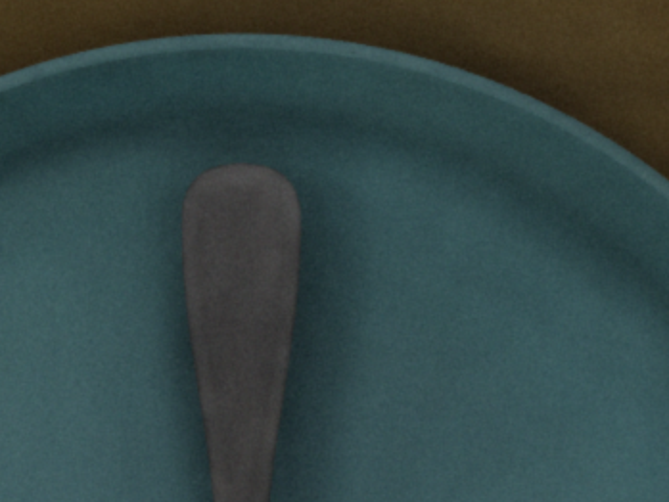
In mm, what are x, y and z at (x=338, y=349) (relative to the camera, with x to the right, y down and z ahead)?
(1, 15, 161)

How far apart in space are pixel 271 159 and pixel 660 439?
72 mm

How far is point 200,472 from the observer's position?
0.159 m

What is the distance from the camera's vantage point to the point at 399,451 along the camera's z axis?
16.2cm

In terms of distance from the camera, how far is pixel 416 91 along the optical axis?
148 millimetres

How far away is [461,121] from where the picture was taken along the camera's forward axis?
0.153m

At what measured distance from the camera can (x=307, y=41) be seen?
0.140m

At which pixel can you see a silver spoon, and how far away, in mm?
[223, 215], 143 mm

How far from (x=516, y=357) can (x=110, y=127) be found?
7.0 centimetres

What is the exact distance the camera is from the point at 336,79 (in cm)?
14.8

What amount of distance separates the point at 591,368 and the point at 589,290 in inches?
0.47

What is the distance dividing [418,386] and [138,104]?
0.059 m

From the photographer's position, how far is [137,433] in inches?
6.23

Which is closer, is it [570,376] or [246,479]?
[246,479]

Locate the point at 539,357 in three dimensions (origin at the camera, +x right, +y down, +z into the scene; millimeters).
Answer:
(31, 16, 164)

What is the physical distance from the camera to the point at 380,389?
162mm
